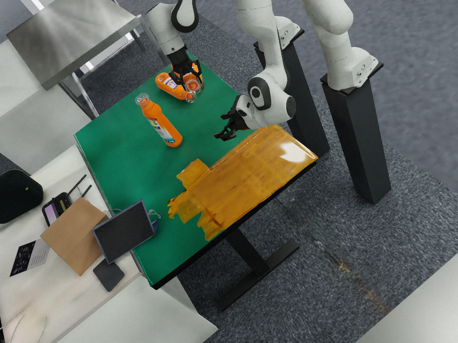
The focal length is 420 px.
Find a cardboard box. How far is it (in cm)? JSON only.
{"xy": [76, 237], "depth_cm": 171.2}
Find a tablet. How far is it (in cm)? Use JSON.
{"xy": [108, 236], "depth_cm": 168.5}
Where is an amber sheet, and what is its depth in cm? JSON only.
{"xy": [260, 171], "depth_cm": 173.3}
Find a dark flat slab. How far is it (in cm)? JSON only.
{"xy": [102, 271], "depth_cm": 172.5}
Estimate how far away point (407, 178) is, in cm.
239.2
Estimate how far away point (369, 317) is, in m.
2.02
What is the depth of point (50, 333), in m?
1.64
